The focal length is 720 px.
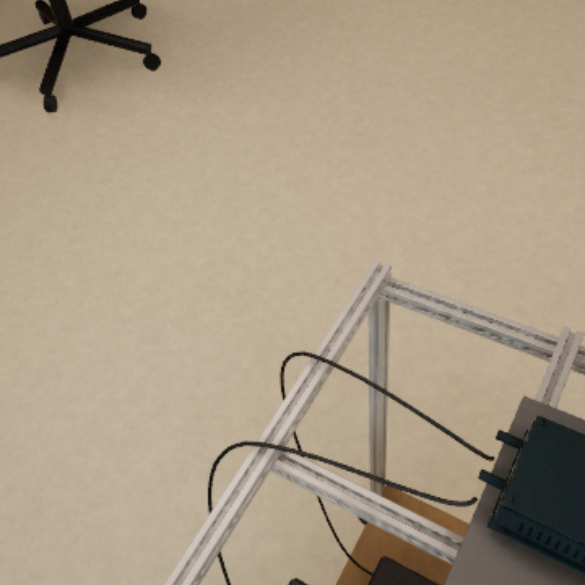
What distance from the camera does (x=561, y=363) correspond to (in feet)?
2.357

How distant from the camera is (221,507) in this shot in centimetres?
64.6

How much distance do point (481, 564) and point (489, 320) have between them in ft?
0.895

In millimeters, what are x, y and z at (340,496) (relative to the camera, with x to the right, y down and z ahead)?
(43, 184, 665)

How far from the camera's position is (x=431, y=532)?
0.644 metres

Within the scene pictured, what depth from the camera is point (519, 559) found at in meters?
0.592

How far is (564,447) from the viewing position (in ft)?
1.938

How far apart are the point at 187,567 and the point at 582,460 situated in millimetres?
335

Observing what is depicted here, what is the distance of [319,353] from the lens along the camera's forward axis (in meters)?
0.742

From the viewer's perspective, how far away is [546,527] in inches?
21.95

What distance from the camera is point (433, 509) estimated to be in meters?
1.193

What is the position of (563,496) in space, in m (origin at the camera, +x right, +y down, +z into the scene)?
(0.207, 0.156, 0.567)

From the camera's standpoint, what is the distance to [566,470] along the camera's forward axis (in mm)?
579

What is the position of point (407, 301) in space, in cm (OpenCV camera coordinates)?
(12.9, 1.0, 81.8)

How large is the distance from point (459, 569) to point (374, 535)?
606 mm
